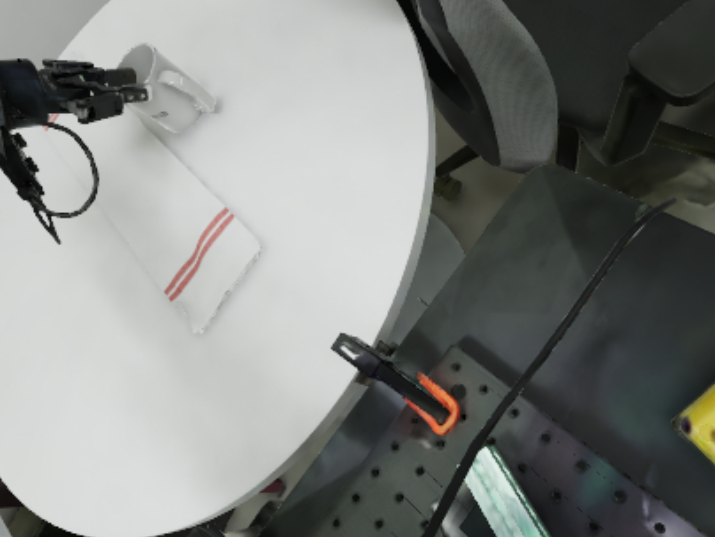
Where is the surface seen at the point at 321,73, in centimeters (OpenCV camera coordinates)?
(-4.6, -24.4, 65.9)

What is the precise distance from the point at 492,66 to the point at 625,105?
0.169 m

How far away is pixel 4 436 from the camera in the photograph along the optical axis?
0.769 metres

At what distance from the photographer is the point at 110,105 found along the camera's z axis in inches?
24.35

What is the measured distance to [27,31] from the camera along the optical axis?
116.3 centimetres

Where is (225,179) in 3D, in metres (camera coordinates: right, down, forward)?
(-0.176, -0.117, 0.690)

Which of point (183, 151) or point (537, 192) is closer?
point (537, 192)

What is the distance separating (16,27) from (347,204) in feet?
3.415

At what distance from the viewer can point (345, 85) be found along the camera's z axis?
634mm

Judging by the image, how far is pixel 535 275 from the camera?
0.391 meters

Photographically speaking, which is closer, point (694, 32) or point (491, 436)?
point (491, 436)

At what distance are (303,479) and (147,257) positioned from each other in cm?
42.0

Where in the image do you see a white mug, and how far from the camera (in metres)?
(174, 87), 0.697 metres

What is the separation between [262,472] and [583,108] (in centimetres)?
66.6

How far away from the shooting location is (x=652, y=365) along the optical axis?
0.342 m

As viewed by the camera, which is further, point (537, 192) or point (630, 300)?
point (537, 192)

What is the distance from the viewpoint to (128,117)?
2.711ft

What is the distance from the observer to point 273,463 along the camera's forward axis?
0.543 metres
